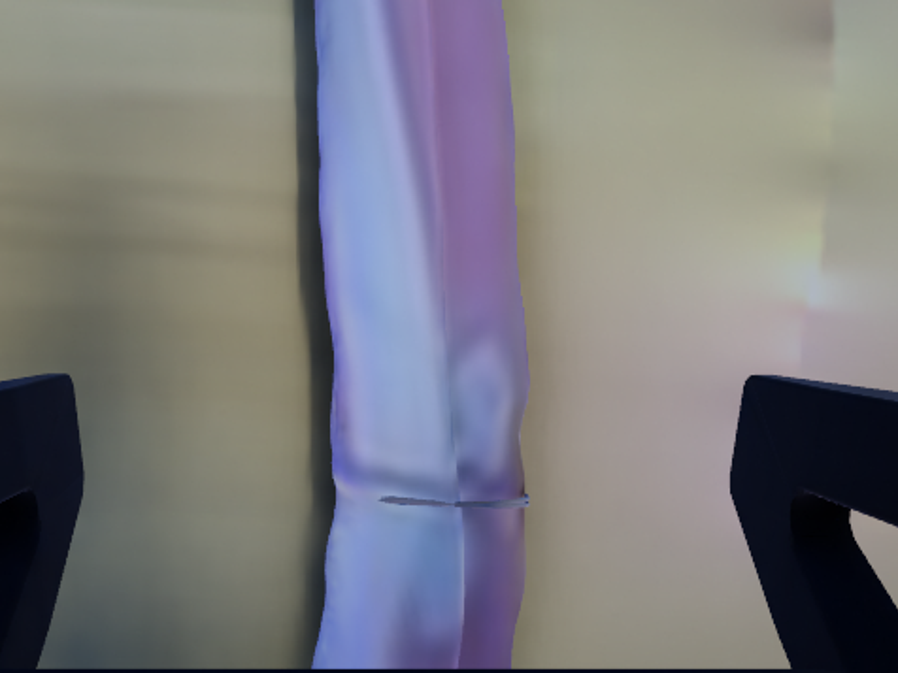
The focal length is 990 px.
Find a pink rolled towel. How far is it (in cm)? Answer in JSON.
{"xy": [391, 72], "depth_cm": 18.0}
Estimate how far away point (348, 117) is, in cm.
18.4
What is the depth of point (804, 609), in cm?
9.1
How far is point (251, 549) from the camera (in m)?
0.21
